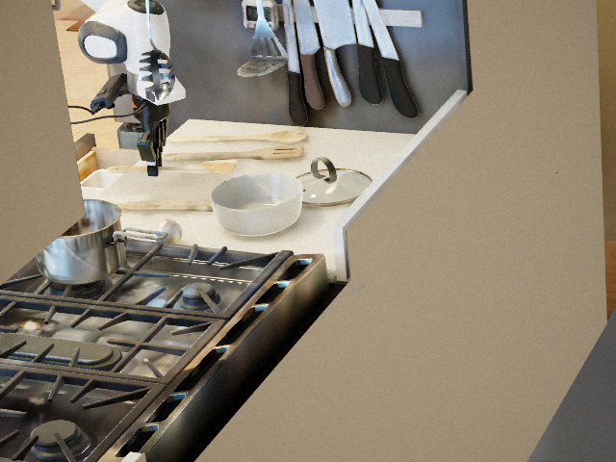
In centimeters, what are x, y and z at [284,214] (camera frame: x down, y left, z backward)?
(-3.1, 4.4, -350.4)

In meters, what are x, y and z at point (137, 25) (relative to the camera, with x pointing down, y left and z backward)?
(-0.390, 0.324, -3.574)

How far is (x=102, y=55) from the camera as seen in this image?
3.62 m

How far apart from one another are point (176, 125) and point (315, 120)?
1.107 feet

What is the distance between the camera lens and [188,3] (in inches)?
157.55

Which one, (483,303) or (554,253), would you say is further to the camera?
(554,253)

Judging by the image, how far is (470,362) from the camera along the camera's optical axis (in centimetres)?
396.8

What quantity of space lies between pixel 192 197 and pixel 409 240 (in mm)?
455

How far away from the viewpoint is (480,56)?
386.2 cm

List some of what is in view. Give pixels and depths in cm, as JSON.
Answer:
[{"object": "stovetop grates", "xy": [165, 248], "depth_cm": 341.3}, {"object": "wooden turner", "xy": [230, 165], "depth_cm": 372.3}, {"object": "stovetop grate", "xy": [191, 324], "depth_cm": 313.0}, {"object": "steel turner", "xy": [263, 24], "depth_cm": 316.0}, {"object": "black handled knife", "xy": [407, 109], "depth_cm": 388.0}, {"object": "steel saucepan", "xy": [82, 251], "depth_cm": 326.2}]

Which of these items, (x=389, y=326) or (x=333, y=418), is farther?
(x=389, y=326)

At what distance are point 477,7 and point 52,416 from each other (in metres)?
1.35

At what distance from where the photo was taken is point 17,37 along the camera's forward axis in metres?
2.27

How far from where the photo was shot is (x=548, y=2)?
4265 millimetres

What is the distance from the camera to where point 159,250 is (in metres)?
3.41

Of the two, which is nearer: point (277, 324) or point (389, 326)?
point (277, 324)

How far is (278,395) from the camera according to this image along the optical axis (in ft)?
10.06

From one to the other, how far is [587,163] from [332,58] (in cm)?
103.9
